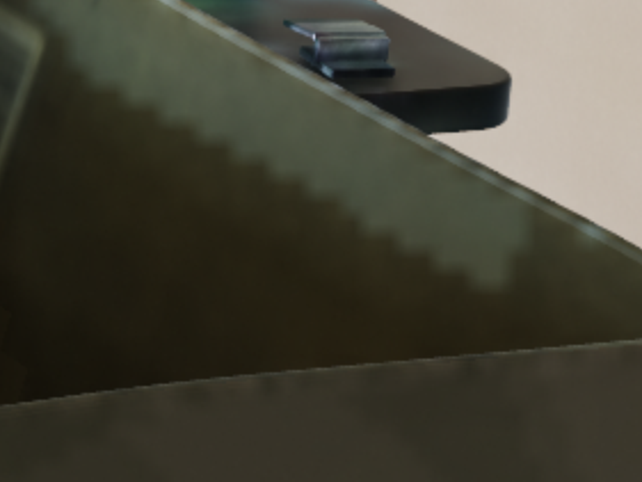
| estimated 3D distance, the point at (398, 62) to the stepped metal block located at (343, 49) (meters) | 0.03 |
| the point at (423, 327) → the point at (108, 396) length (meters) | 0.25 |
| the stepped metal block located at (343, 49) depth estimate (meters) | 2.47 |
| the point at (398, 62) observed depth (meters) | 2.49 |
| the point at (423, 327) vs the point at (28, 428) depth delta (meters) | 0.24 |
| camera range to the point at (53, 464) (meters) | 1.57 |
| the point at (108, 396) distance from viewpoint (meters) | 1.58 |
| distance from camera to the point at (359, 58) (meters) | 2.47 |
